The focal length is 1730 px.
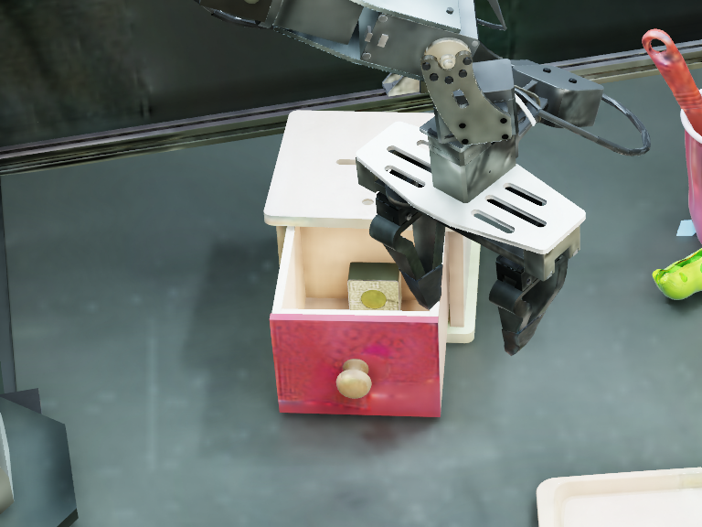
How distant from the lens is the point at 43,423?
118.5cm

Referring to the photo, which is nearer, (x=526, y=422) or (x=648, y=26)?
(x=526, y=422)

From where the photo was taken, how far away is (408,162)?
1064mm

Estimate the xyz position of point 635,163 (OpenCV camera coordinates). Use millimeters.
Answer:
(243, -85, 1477)

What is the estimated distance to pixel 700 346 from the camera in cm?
127.1

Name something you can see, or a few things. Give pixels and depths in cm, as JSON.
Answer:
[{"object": "red utensil", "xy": [681, 72], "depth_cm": 129.3}]

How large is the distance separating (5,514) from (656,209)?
60.0 centimetres

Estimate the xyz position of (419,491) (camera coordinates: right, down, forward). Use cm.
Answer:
(4.6, 15.2, 115.6)

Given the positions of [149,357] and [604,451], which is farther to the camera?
[149,357]

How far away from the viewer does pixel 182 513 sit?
1147 mm

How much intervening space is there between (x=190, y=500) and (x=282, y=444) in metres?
0.08

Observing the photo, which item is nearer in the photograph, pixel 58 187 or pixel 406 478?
pixel 406 478

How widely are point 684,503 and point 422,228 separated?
25.0cm

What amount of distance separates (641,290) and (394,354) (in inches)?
9.80

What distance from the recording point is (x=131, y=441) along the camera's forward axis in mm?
1208

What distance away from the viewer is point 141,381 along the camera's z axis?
4.140ft

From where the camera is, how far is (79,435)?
1215 millimetres

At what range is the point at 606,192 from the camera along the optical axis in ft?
4.73
